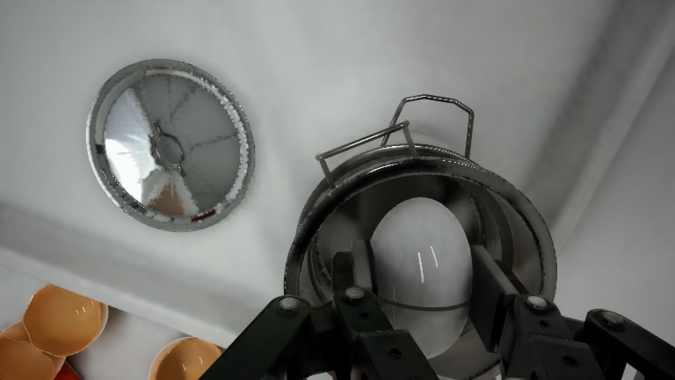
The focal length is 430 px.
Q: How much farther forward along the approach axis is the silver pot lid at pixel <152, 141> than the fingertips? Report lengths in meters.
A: 0.093 meters
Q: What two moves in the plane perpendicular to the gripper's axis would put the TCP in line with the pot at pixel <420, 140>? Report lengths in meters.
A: 0.009 meters to the right, 0.039 meters up
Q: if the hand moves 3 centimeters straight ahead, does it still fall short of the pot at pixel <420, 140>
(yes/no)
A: yes
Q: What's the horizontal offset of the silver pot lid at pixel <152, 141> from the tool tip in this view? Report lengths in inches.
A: 5.3 inches to the left
